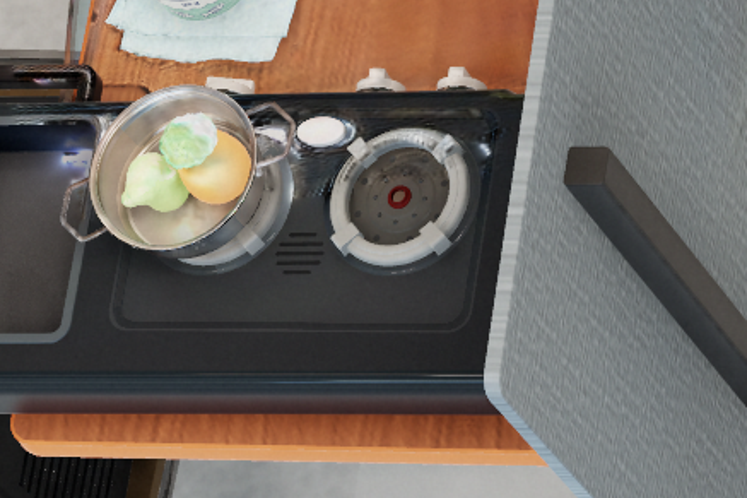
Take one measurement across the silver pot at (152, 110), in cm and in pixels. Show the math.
Physical size ~ 10.3 cm
Edges: (157, 256), (198, 85)
Apparent size = sqrt((198 - 157)**2 + (256 - 85)**2) = 176 px
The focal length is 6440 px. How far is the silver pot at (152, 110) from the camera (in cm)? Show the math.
Distance from the camera = focal length * physical size / apparent size = 6440 * 10.3 / 176 = 376.9 cm
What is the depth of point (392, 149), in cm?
354.4
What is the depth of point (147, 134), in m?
3.599
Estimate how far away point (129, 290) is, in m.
3.583
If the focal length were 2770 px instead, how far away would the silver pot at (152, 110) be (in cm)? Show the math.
Distance from the camera = focal length * physical size / apparent size = 2770 * 10.3 / 176 = 162.1 cm
